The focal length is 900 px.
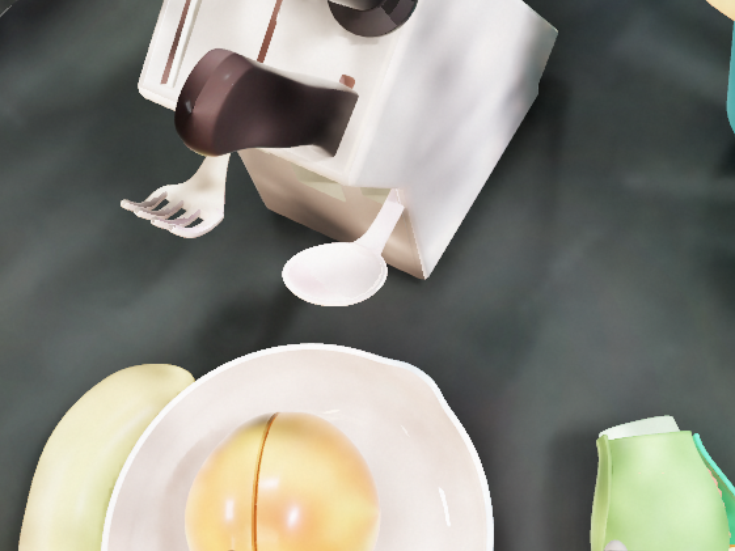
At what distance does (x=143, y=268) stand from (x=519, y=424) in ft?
0.498

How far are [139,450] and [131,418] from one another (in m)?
0.011

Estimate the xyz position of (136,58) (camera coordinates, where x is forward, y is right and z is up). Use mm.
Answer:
(389, -97, 92)

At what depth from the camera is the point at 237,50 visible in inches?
9.25

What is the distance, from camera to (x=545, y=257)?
1.052ft

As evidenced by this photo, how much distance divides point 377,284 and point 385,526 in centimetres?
9.0

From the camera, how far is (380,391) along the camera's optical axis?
29.4 cm

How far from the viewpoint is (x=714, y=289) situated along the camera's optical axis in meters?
0.306

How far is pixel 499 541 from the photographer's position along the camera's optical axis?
282 millimetres

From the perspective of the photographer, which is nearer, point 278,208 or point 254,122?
point 254,122

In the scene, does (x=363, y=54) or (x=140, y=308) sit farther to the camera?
(x=140, y=308)

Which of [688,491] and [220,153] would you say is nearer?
[220,153]

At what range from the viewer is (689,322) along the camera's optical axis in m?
0.302

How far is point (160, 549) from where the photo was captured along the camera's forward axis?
288 millimetres

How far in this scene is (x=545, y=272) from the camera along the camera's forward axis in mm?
318

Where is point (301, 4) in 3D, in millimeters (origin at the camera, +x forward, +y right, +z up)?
(227, -16, 68)

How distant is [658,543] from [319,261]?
119mm
